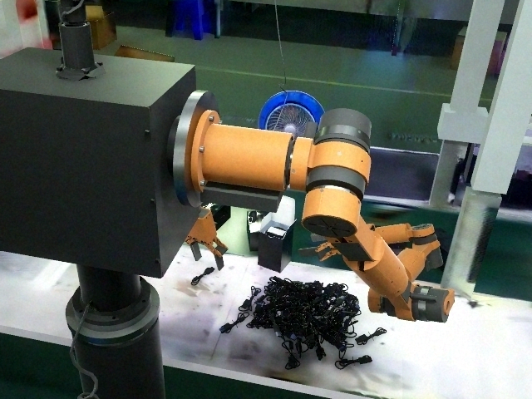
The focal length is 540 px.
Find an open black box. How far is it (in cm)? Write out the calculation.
Position in the image: (268, 248)
Edges: (259, 231), (293, 235)
Apparent size = √((293 - 259)² + (235 - 231)²) = 34 px
Actual size ≈ 9.4 cm
Depth = focal length × actual size / apparent size = 540 × 9.4 / 34 = 149.3 cm
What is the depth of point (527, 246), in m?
1.657
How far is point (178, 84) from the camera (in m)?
0.745
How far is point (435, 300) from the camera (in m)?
0.932
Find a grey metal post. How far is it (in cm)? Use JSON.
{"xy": [477, 226], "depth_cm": 131.2}
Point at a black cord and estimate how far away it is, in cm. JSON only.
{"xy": [366, 360], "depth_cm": 122.4}
